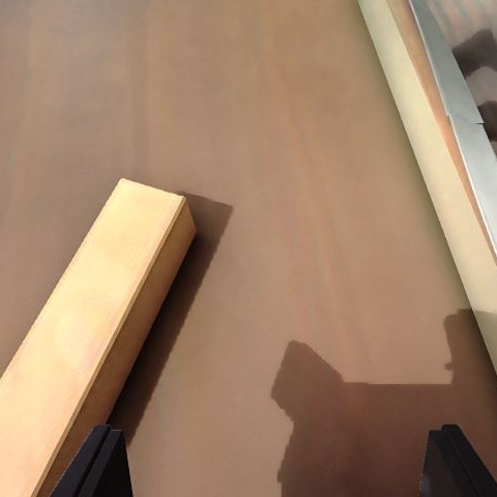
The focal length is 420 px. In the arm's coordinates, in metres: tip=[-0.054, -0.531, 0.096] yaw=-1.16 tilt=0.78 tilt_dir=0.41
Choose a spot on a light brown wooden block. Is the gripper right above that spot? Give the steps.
Light brown wooden block: pixel (104, 334)
Where the gripper would land: (272, 456)
Gap right in the image: about -0.066 m
Gap up in the image: about 0.043 m
Image right, in the arm's axes = (cos(yaw), sin(yaw)) = (cos(-1.16), sin(-1.16)) = (0.399, -0.917)
Image up, in the arm's axes = (-sin(yaw), cos(yaw)) = (0.917, 0.399)
Move = gap right * image right + gap up * image up = -0.066 * (0.399, -0.917) + 0.043 * (0.917, 0.399) = (0.013, 0.078) m
Goal = tip + move = (-0.054, -0.531) + (0.013, 0.078) = (-0.041, -0.453) m
Length of the move = sqrt(0.013^2 + 0.078^2) = 0.079 m
Lined up (within 0.02 m)? 0.079 >= 0.02, so no
